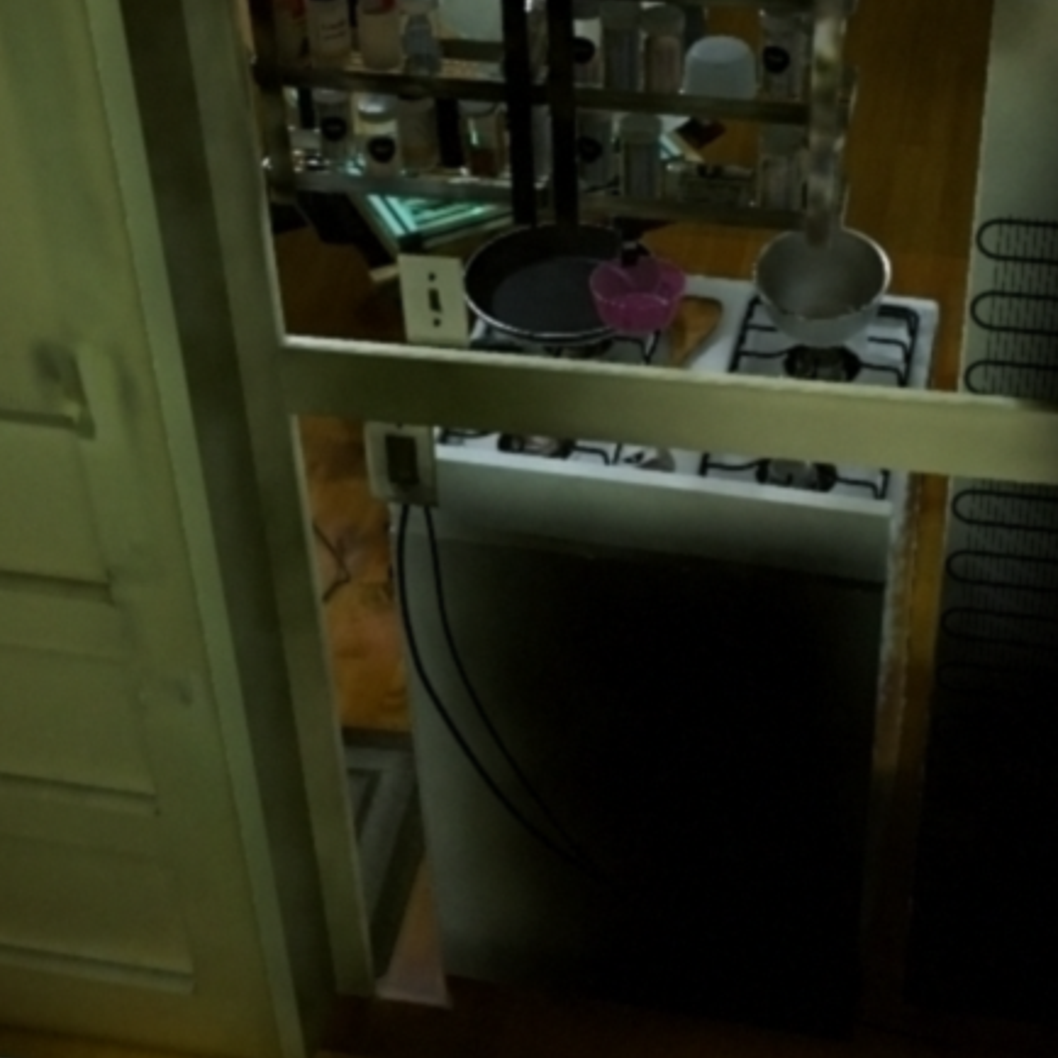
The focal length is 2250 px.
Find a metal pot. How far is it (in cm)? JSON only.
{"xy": [815, 303], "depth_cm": 299.2}
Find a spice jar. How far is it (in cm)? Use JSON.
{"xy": [778, 30], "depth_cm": 222.9}
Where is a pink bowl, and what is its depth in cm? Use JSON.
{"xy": [639, 310], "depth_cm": 274.4}
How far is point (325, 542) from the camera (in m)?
4.113
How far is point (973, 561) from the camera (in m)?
2.659
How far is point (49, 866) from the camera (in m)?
3.087
